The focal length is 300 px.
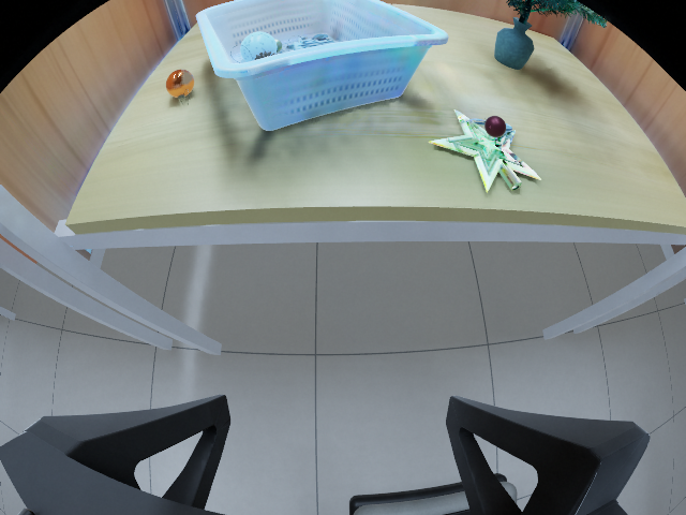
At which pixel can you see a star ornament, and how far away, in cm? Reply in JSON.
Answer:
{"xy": [475, 144], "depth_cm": 31.0}

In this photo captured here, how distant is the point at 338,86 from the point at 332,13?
0.961ft

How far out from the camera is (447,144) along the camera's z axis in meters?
0.31

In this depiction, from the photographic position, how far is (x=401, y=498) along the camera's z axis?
2.096 feet

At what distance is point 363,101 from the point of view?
1.115 feet

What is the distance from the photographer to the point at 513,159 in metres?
0.30

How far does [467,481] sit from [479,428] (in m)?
0.02

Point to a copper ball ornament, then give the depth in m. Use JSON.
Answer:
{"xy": [176, 83], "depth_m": 0.341}

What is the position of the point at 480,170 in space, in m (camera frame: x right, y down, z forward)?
(0.150, -0.095, 0.293)

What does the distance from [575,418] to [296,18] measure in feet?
2.06

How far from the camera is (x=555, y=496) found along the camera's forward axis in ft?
0.12

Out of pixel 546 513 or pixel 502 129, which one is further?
pixel 502 129

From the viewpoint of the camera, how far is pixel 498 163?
29.5 cm

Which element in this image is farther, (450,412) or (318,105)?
(318,105)

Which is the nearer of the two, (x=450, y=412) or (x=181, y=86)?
(x=450, y=412)

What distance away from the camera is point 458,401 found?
96mm

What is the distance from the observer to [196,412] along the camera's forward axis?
8.0 cm

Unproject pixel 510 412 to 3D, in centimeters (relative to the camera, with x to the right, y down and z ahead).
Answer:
(4.9, 4.5, 6.9)
